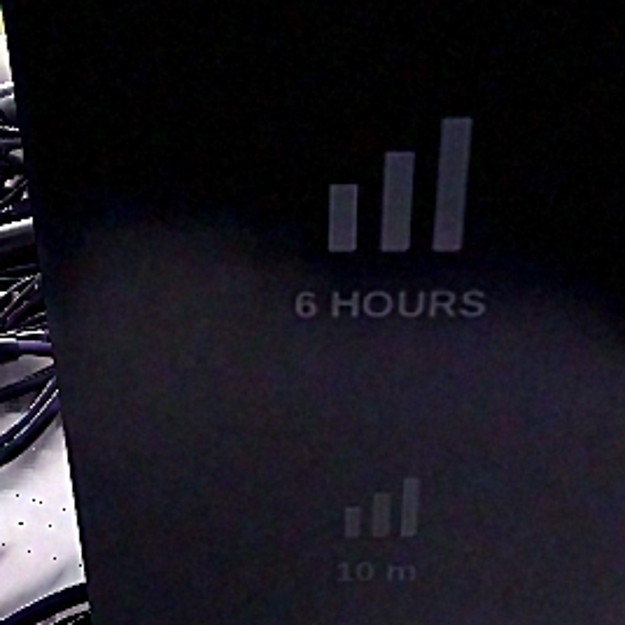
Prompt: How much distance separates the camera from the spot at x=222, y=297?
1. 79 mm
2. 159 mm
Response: 1. 79 mm

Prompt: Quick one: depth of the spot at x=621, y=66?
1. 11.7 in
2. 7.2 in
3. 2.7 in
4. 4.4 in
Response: 3. 2.7 in

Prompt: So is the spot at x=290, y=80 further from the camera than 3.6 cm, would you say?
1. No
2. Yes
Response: 2. Yes

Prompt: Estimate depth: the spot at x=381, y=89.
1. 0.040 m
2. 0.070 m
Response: 2. 0.070 m

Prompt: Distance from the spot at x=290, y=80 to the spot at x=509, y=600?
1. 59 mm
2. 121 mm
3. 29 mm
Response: 1. 59 mm

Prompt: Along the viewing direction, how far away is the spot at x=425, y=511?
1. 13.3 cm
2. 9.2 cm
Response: 2. 9.2 cm

